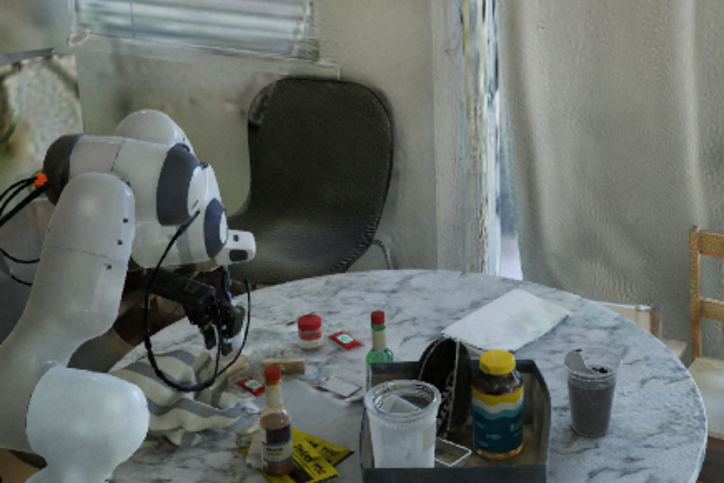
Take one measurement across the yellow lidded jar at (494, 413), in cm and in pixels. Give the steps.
Physical size ≈ 7.7 cm
Edge pixels: (472, 413), (522, 413)
Size in pixels = 522 - 472 = 50 px
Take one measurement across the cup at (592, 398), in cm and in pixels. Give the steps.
Physical size ≈ 14.2 cm
Edge pixels: (592, 346), (592, 435)
Size in pixels = 435 - 346 = 89 px
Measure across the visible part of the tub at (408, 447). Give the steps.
Physical size ≈ 10.0 cm
Edge pixels: (369, 423), (436, 423)
Size in pixels = 436 - 369 = 67 px
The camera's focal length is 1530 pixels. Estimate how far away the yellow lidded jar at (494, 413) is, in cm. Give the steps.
Depth = focal length × physical size / size in pixels = 1530 × 7.7 / 50 = 235.6 cm
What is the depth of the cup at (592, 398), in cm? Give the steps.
Depth = focal length × physical size / size in pixels = 1530 × 14.2 / 89 = 244.1 cm
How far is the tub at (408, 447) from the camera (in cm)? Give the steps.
Depth = focal length × physical size / size in pixels = 1530 × 10.0 / 67 = 228.4 cm
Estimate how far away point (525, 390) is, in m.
2.481
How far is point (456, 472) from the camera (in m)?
2.182
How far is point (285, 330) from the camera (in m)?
2.831
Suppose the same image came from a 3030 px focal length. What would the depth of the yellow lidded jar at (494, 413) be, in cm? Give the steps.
Depth = focal length × physical size / size in pixels = 3030 × 7.7 / 50 = 466.6 cm
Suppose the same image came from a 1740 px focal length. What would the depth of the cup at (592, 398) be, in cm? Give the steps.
Depth = focal length × physical size / size in pixels = 1740 × 14.2 / 89 = 277.6 cm
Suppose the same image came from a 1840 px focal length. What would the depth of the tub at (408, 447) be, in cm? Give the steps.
Depth = focal length × physical size / size in pixels = 1840 × 10.0 / 67 = 274.6 cm
